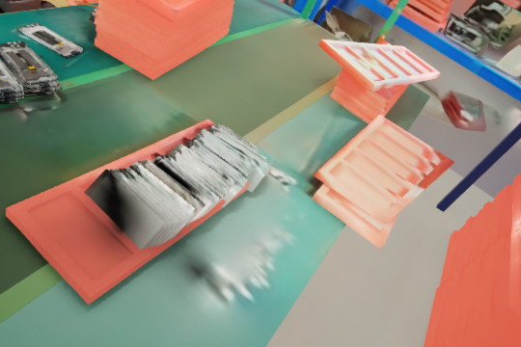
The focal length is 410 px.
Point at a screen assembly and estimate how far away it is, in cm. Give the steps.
Location: (54, 43)
Edge pixels: (26, 25), (76, 54)
Apparent size = √((76 − 26)² + (54 − 25)²) = 58 px
Real size ≈ 16.0 cm
Depth = focal length × real size ÷ apparent size = 410 × 16.0 ÷ 58 = 113.1 cm
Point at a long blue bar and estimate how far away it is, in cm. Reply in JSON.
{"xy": [489, 62], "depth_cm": 233.6}
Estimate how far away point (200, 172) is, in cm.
87.1
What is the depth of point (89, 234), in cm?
71.1
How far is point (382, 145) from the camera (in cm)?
131.0
